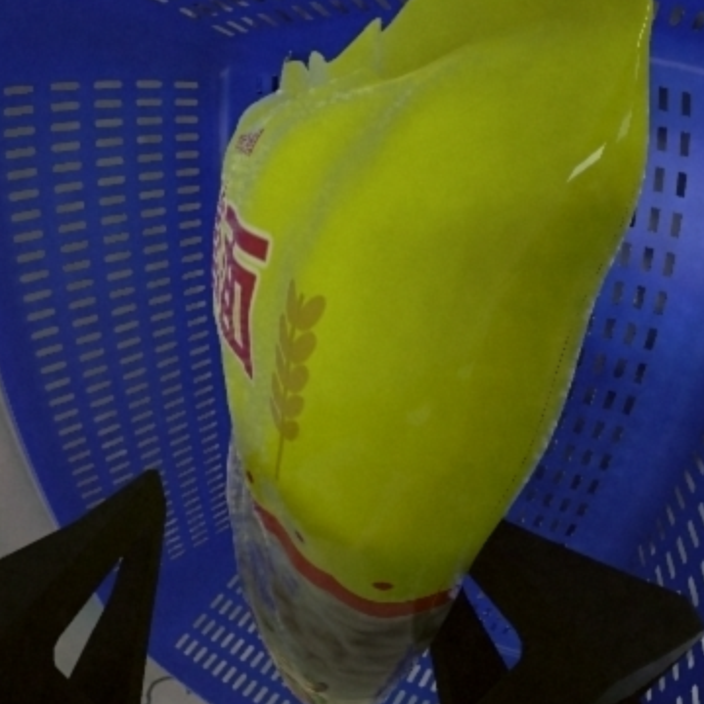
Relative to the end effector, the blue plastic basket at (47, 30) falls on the left.
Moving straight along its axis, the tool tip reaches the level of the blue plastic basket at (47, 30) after 59 mm.
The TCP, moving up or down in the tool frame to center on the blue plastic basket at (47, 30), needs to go 130 mm up.
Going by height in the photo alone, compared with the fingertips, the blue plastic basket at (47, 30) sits higher.
